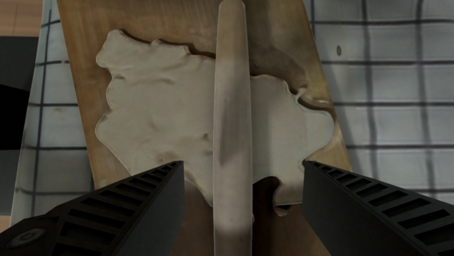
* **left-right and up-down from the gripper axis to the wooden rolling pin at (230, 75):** left 6 millimetres, then up 57 millimetres
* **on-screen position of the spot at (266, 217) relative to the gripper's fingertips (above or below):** below
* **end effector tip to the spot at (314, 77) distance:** 107 millimetres
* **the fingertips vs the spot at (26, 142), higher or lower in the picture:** lower
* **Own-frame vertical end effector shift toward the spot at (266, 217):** down
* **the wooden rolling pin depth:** 113 millimetres
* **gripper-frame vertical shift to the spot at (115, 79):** up 57 millimetres
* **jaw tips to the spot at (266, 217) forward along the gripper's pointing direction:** 40 millimetres
